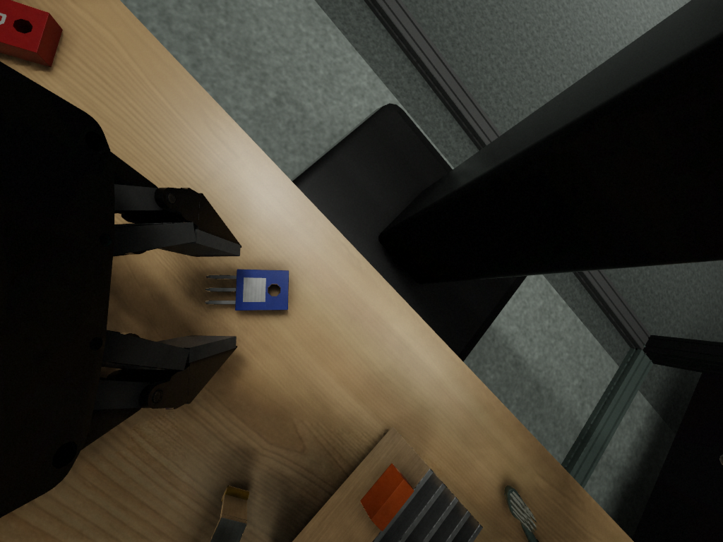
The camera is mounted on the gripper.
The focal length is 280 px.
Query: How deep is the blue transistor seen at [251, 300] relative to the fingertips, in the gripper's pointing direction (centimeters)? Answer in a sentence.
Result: In the gripper's forward direction, the gap from the tips to the blue transistor seen at [251, 300] measures 2.6 cm.
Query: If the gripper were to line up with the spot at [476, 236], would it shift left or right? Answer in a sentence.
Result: Horizontally, the spot at [476, 236] is offset from the gripper to the right.
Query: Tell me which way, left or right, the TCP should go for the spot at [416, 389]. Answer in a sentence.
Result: To grasp the spot at [416, 389], the jaws have to slide right.
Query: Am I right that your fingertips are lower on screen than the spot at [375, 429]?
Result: No.
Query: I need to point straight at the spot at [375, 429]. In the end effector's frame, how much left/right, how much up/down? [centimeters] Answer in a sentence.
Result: The alignment correction needed for the spot at [375, 429] in the tool frame is 8.5 cm to the right and 9.7 cm down.
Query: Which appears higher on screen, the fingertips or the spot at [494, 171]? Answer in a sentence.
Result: The spot at [494, 171] is higher in the picture.
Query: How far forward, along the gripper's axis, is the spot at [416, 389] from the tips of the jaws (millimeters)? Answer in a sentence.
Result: The fingertips would draw level with the spot at [416, 389] after a forward move of 82 mm.
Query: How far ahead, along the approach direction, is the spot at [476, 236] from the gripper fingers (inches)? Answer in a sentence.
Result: Depth-wise, along the approach, the spot at [476, 236] lies in front of the fingers by 9.2 in.
